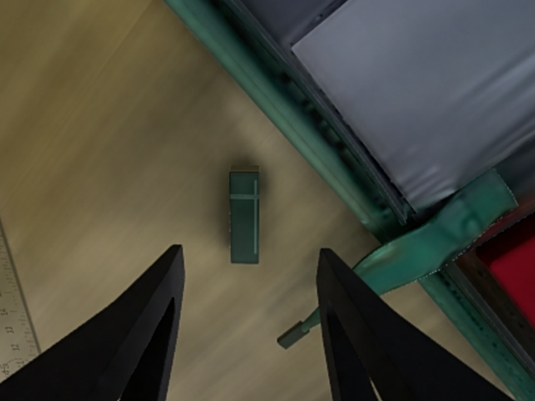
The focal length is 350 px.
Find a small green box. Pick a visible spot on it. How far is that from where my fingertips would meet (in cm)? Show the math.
Where the fingertips would meet: at (250, 262), depth ≈ 10.8 cm
Small green box: at (238, 186), depth ≈ 12.8 cm
Forward = object depth − fingertip depth = 12.8 − 10.8 = 2.0 cm
Right of the fingertips ≈ -0.4 cm
Down from the fingertips ≈ -2.1 cm
Total distance = √(forward² + right² + down²) = √(2.0² + (-0.4)² + (-2.1)²) = 2.9 cm
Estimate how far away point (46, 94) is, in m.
0.131
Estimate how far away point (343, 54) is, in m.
0.098
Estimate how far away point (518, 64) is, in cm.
10.5
